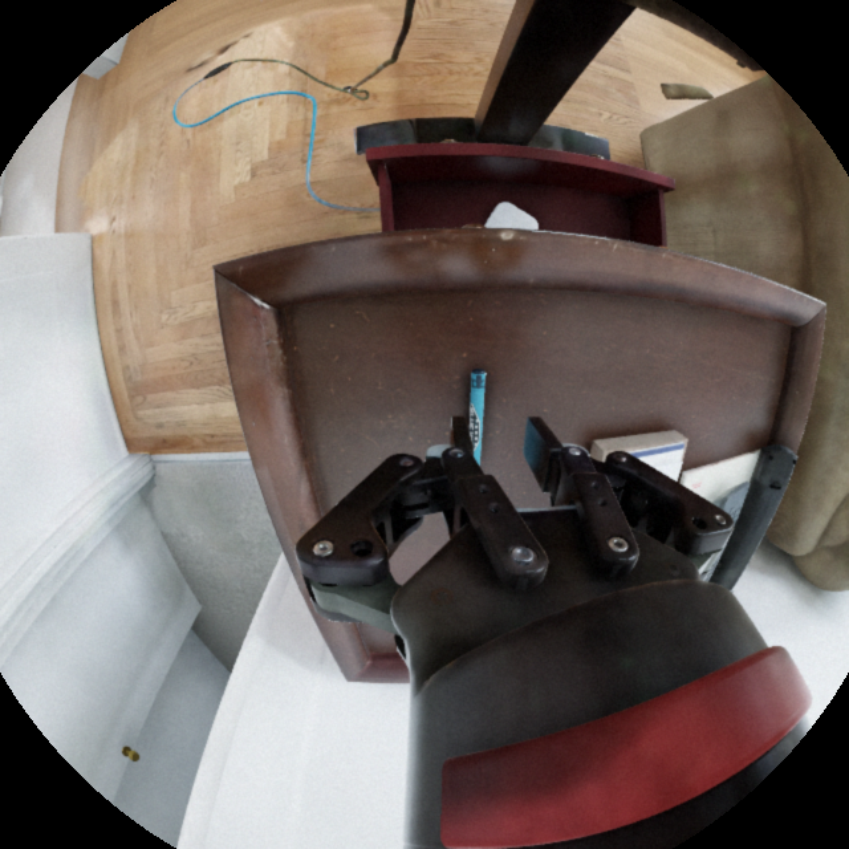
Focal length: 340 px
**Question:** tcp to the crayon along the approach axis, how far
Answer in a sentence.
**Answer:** The crayon is 1.4 in ahead.

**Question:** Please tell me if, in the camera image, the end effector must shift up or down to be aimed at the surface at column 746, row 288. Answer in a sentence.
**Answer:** Shift up.

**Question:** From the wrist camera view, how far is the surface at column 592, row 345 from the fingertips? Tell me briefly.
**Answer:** Roughly 3.7 in.

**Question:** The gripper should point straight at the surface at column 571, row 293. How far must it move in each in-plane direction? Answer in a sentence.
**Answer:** It needs 2.1 in to the right and 2.8 in up.

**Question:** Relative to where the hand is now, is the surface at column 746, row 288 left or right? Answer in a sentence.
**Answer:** I'd say right.

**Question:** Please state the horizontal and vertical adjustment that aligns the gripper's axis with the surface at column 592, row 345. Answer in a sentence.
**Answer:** The in-plane displacement from the gripper axis to the surface at column 592, row 345 amounts to 2.8 in to the right and 1.6 in up.

